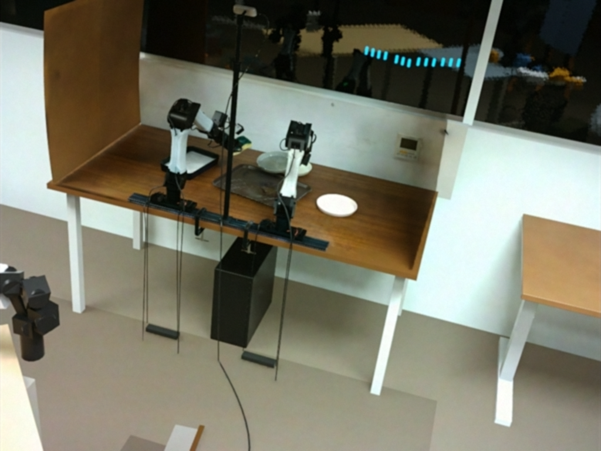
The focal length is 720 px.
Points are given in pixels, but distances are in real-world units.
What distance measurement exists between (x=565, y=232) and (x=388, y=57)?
45.61 inches

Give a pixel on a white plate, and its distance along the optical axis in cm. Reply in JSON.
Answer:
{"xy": [331, 201], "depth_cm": 336.5}

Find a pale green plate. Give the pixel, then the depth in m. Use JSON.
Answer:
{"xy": [269, 160], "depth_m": 3.502}

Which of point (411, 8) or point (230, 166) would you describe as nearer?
point (230, 166)

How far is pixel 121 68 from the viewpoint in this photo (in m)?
3.566

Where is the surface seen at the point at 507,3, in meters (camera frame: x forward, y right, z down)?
(3.136, 0.896, -0.962)

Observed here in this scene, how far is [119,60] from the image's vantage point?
352.7 centimetres

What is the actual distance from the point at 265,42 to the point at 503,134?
121.8 centimetres

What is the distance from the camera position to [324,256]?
9.794ft

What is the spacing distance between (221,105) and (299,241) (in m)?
1.063

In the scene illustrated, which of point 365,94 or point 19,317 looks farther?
point 365,94

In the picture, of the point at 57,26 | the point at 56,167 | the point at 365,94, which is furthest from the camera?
the point at 365,94

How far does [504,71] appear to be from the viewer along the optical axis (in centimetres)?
327.0

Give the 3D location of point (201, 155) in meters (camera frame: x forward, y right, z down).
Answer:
(3.610, -0.493, -0.350)

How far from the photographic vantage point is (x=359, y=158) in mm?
3628

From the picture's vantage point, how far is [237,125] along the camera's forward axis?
3.338 meters

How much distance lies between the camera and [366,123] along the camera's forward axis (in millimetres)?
3530

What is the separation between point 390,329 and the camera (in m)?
3.166

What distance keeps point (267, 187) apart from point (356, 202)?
1.389 ft
